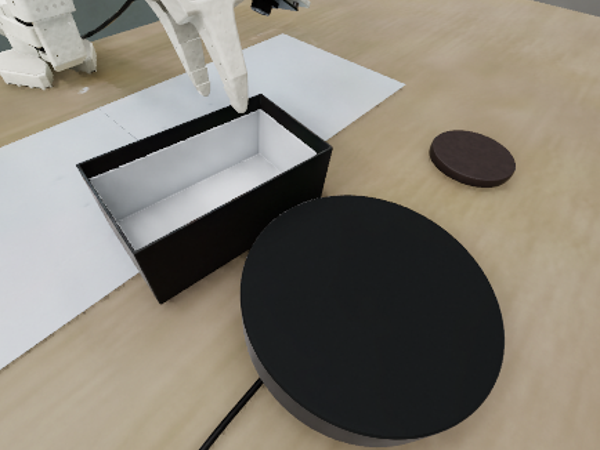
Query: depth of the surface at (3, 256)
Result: about 22.2 cm
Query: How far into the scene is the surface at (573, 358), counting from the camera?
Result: about 22.0 cm
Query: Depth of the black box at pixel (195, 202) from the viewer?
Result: about 26.5 cm
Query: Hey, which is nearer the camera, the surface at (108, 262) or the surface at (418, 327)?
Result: the surface at (418, 327)
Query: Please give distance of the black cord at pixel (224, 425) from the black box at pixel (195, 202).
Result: about 16.2 cm
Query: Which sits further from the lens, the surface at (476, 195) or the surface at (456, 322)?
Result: the surface at (476, 195)
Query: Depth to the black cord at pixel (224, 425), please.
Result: about 17.3 cm
